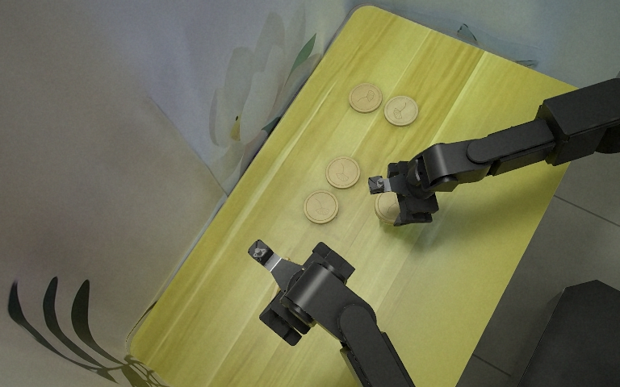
- If I drew a straight line from pixel (595, 339) to the pale wooden coaster seen at (399, 116), how long would it be in m? Leave out the unit.
= 0.83
- Is pixel (434, 190) nearer to the point the photo was taken from than the pale wooden coaster seen at (399, 116)? True or false?
= True
- I'd like the distance from the camera to pixel (343, 168). Use m. Leave out the unit.
= 1.28
- Which lies at a shorter distance from the camera: the tan wooden coaster seen at (342, 178) or pixel (595, 339)?
= tan wooden coaster seen at (342, 178)
- Estimate how far from the lens pixel (584, 114) is. Use m. Leave out the unit.
= 0.98
- How do pixel (338, 166) and pixel (601, 292) compare, which is closer to the camera?
= pixel (338, 166)
